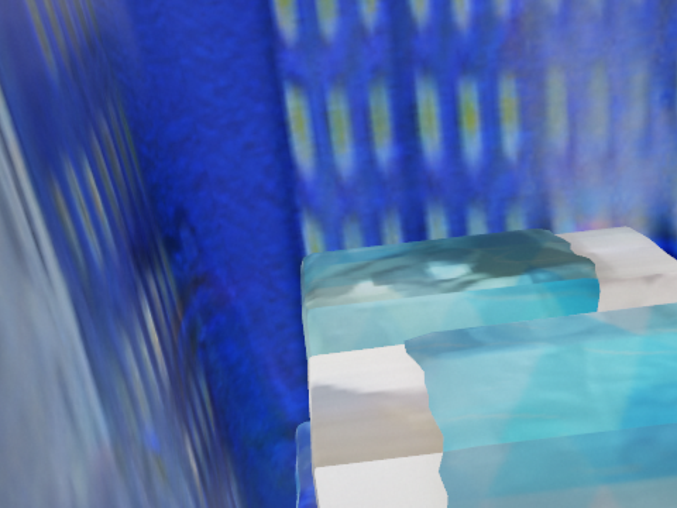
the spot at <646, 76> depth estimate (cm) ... 36.6
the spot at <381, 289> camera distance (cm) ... 27.9
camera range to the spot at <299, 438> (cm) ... 36.4
